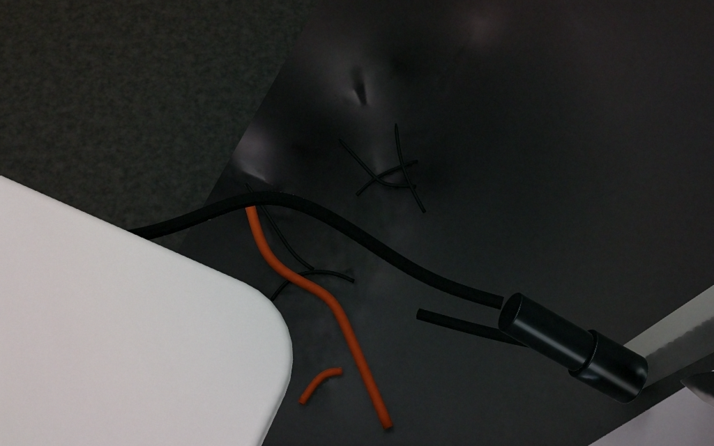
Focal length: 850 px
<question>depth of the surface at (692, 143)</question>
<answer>130 cm</answer>
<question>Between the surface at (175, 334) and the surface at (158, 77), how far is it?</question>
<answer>102 cm</answer>
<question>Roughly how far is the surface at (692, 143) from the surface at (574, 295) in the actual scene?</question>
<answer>33 cm</answer>
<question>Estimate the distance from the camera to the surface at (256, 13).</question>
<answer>132 cm</answer>
